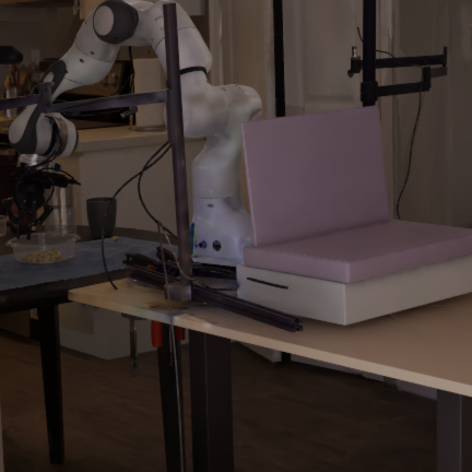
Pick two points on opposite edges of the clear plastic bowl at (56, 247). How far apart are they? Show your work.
Real size: about 15.8 cm
Edge pixels: (13, 248), (74, 248)
Size in pixels = 74 - 13 = 61 px
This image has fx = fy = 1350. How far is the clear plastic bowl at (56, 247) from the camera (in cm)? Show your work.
Depth = focal length * real size / size in pixels = 1350 * 15.8 / 61 = 349.7 cm
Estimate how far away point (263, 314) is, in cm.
256.6
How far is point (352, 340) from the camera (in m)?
2.467
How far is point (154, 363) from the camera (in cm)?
542.2
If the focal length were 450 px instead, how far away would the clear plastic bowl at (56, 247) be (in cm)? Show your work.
Depth = focal length * real size / size in pixels = 450 * 15.8 / 61 = 116.6 cm
